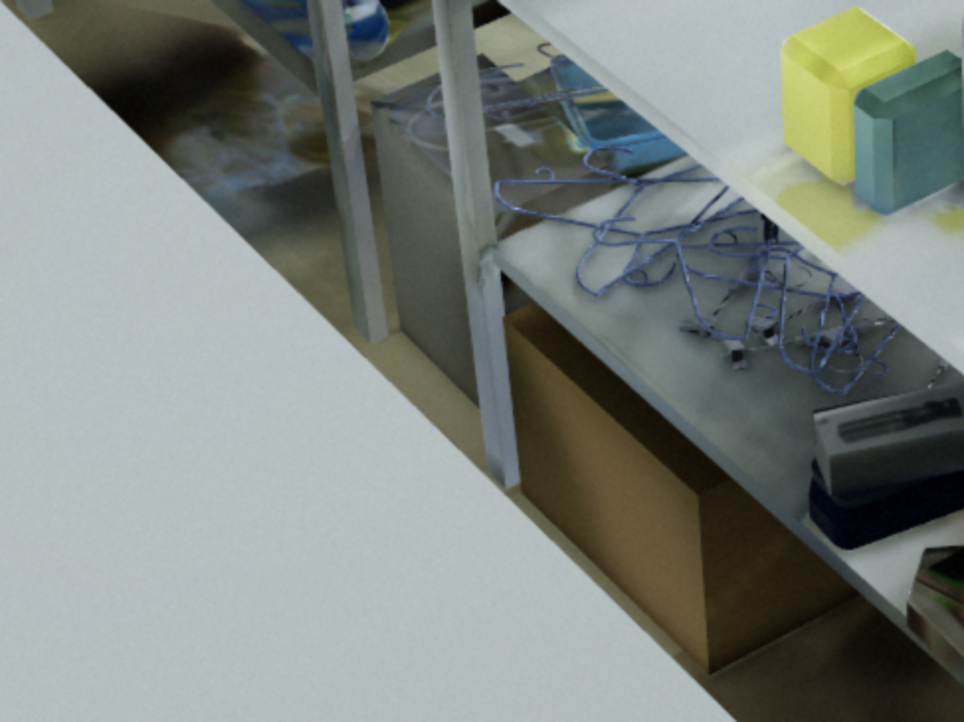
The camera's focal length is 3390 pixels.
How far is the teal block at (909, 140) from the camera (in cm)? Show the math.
Real size: about 15.1 cm
Edge pixels: (902, 69), (915, 201)
Apparent size = sqrt((915 - 902)^2 + (201 - 69)^2) = 133 px
Depth = focal length * real size / apparent size = 3390 * 15.1 / 133 = 384.9 cm
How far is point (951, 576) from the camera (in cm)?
391.9
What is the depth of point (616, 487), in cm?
452.8
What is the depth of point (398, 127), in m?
4.803
